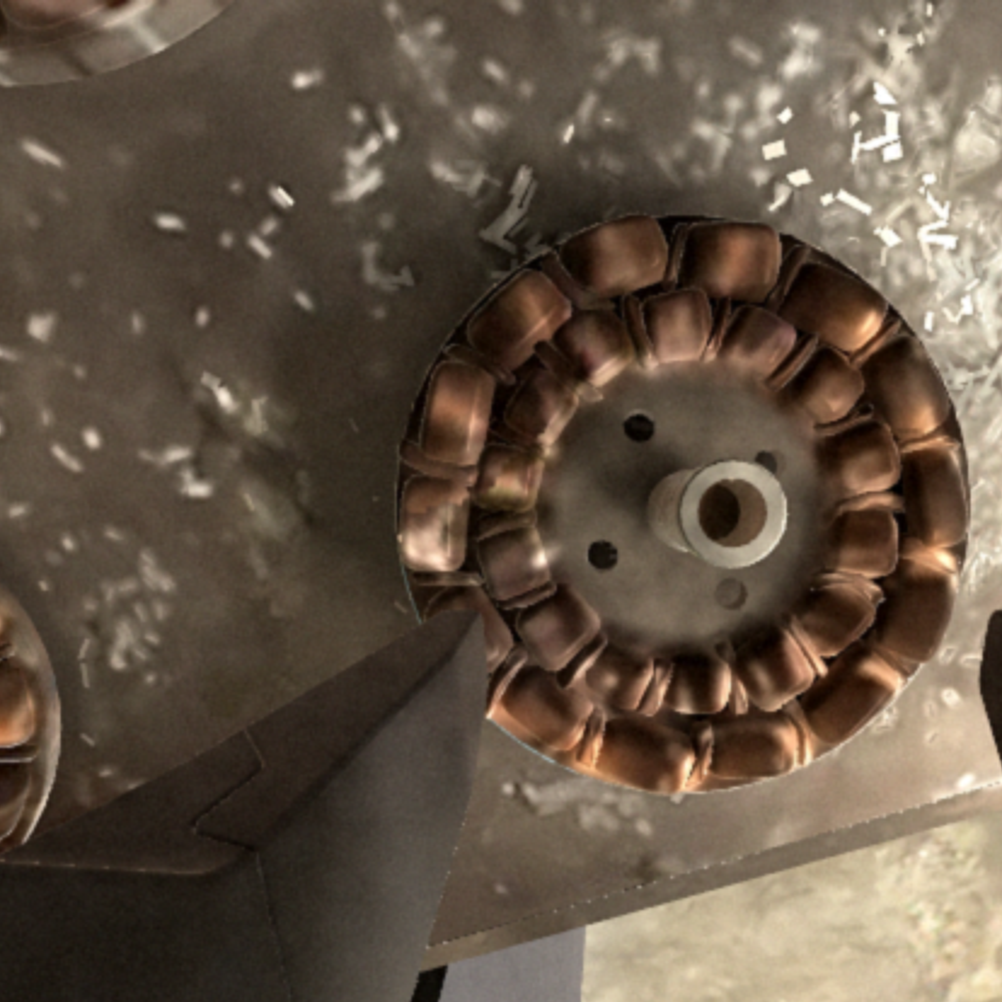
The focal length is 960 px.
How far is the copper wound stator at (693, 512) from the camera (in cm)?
21.9
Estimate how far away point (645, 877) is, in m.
0.310
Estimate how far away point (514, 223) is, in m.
0.246
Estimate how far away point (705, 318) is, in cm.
21.8
